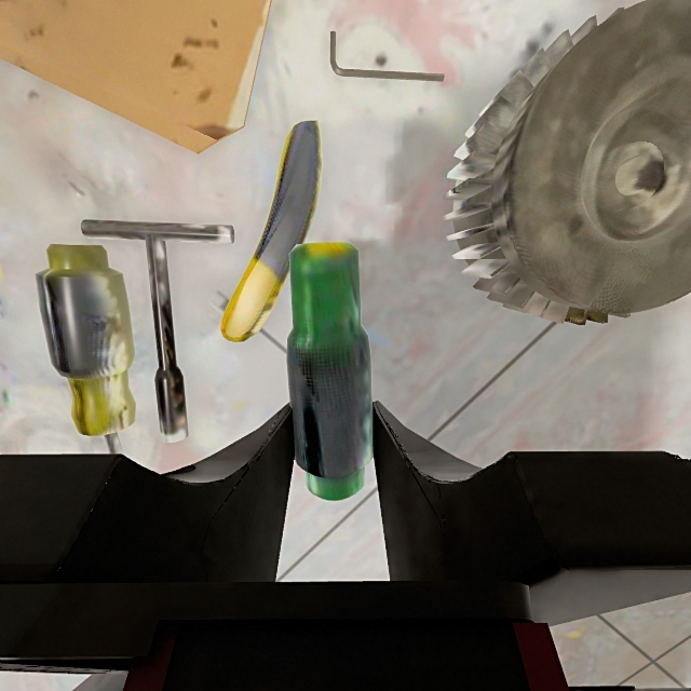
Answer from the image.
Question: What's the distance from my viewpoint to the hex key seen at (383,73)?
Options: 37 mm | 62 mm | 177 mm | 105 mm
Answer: 177 mm

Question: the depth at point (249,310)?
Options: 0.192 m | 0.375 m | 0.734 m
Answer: 0.192 m

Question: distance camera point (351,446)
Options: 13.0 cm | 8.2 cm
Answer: 13.0 cm

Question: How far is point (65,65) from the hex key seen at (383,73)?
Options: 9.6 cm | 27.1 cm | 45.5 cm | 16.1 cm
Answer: 16.1 cm

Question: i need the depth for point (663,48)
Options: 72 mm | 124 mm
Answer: 124 mm

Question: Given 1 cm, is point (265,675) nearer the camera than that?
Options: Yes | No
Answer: No

